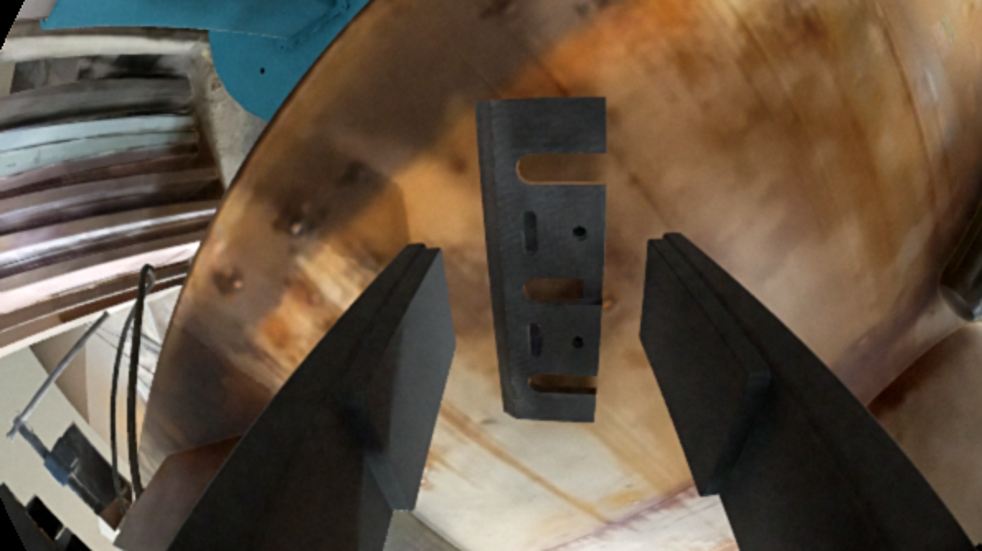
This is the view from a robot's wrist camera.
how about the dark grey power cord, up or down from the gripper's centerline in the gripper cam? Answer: down
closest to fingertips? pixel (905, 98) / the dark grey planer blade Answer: the dark grey planer blade
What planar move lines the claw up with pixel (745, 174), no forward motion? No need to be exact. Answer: right 5 centimetres, up 2 centimetres
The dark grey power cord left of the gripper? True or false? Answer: true
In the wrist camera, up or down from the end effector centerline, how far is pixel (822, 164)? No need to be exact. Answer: up 3 centimetres
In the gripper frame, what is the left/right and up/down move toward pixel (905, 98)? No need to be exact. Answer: right 11 centimetres, up 5 centimetres
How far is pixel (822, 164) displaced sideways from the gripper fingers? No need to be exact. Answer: right 7 centimetres
